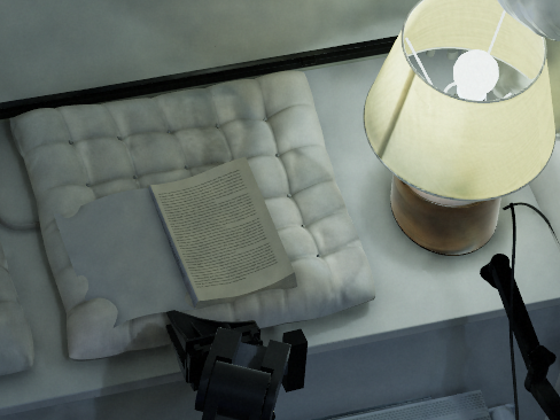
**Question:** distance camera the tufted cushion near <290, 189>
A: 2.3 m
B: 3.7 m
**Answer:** B

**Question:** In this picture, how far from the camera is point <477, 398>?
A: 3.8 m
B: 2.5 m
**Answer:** A

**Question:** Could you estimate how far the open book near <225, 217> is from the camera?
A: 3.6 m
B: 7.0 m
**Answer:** A

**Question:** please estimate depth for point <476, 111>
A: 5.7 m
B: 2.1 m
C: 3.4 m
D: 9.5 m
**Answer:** C

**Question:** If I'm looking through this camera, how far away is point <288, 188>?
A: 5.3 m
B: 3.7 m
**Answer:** B

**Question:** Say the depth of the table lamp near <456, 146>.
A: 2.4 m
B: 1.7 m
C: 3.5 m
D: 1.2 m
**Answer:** C

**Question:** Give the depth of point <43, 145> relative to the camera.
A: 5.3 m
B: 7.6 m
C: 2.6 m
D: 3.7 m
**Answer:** D

